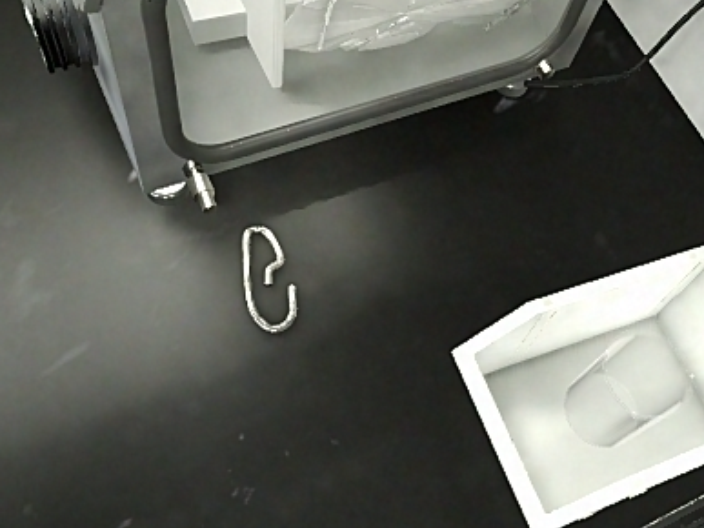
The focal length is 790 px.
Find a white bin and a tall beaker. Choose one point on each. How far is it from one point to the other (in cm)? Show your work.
White bin: at (526, 423), depth ≈ 65.1 cm
Tall beaker: at (663, 386), depth ≈ 62.6 cm
Offset in the image plane ≈ 11.0 cm
Depth offset = 65.1 − 62.6 = 2.5 cm
Straight-line distance = √(offset in the image plane² + depth offset²) = √(11.0² + 2.5²) = 11.3 cm
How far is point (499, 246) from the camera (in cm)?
72.5
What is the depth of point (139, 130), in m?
0.58
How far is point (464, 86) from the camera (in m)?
0.72
